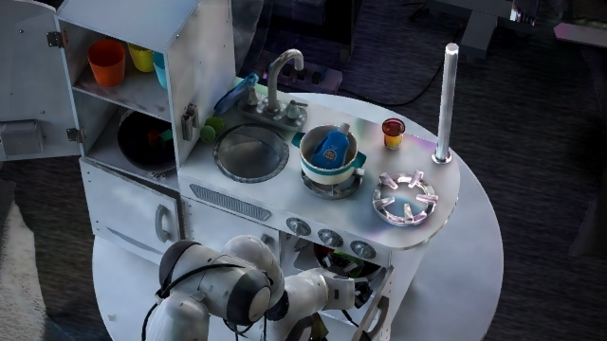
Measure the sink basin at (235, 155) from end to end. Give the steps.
Physical size ≈ 16.8 cm
Opposite edges: (212, 153), (289, 153)
Size in the image = 289 - 212 = 77 px
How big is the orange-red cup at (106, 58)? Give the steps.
Physical size ≈ 10.0 cm
Opposite edges: (106, 39), (106, 86)
Size in the image = 86 - 39 = 47 px
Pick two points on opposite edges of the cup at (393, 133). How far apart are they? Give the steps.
Physical size ≈ 7.1 cm
Opposite edges: (393, 117), (393, 149)
Size in the image = 149 - 117 = 32 px
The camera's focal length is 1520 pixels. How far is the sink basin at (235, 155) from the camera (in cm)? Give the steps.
Depth = focal length × physical size / size in the image = 1520 × 16.8 / 77 = 331.6 cm
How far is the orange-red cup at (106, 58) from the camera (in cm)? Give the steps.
Depth = focal length × physical size / size in the image = 1520 × 10.0 / 47 = 323.4 cm
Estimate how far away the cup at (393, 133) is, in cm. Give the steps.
Depth = focal length × physical size / size in the image = 1520 × 7.1 / 32 = 337.2 cm
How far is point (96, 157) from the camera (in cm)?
343.2
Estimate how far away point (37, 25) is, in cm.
309.1
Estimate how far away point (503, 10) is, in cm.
508.3
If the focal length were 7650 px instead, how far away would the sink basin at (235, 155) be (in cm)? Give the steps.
Depth = focal length × physical size / size in the image = 7650 × 16.8 / 77 = 1669.1 cm
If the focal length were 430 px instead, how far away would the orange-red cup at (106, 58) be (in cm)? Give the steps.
Depth = focal length × physical size / size in the image = 430 × 10.0 / 47 = 91.5 cm
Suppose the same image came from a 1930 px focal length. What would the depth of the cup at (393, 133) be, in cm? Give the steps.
Depth = focal length × physical size / size in the image = 1930 × 7.1 / 32 = 428.2 cm
